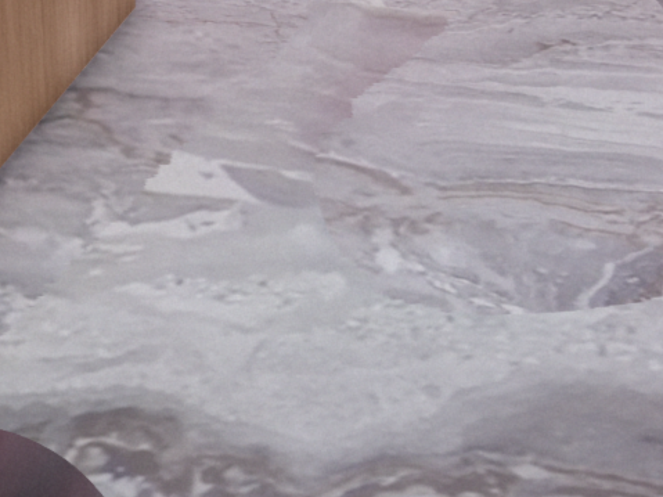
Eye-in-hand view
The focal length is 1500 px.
viewer distance to the spot at pixel (57, 320) (meters): 0.298
distance between the spot at pixel (649, 374) and the spot at pixel (582, 14) (meters): 0.160
the spot at pixel (623, 22) depth estimate (meters): 0.427
which farther the spot at pixel (582, 14) or the spot at pixel (165, 334): spot at pixel (582, 14)
the spot at pixel (271, 170)/the spot at pixel (649, 374) closer to camera: spot at pixel (649, 374)
